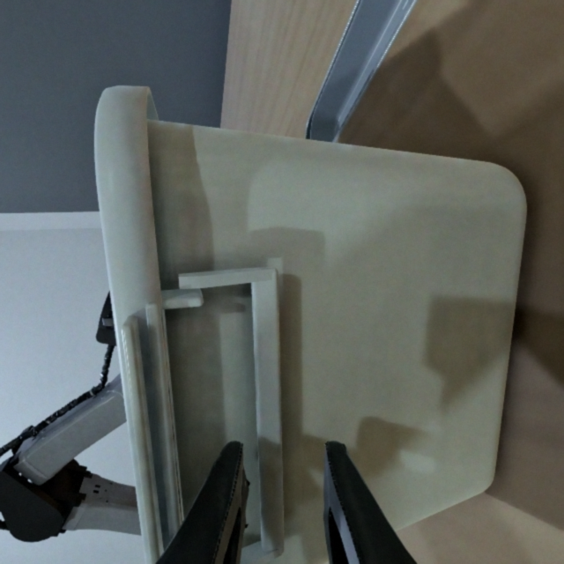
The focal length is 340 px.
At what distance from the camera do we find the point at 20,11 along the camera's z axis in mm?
790

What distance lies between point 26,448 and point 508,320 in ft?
1.872

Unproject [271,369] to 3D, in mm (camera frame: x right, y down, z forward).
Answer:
(-3, 24, 92)

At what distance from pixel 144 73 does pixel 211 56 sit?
0.203m

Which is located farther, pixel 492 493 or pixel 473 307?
pixel 492 493

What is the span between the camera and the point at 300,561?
0.398 ft

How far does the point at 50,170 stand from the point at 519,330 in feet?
5.360

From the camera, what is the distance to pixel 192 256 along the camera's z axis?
0.089m

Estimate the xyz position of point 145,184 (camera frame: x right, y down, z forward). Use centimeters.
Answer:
(-2.9, -2.1, 7.1)

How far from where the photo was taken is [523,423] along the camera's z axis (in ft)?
0.460

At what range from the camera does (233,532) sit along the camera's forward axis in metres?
0.079

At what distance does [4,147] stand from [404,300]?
1551mm

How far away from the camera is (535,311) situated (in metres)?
0.132

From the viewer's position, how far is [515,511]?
5.77 inches

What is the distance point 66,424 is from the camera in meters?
0.454

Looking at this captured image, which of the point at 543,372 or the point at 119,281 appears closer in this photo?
the point at 119,281

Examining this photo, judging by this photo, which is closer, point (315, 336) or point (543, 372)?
point (315, 336)
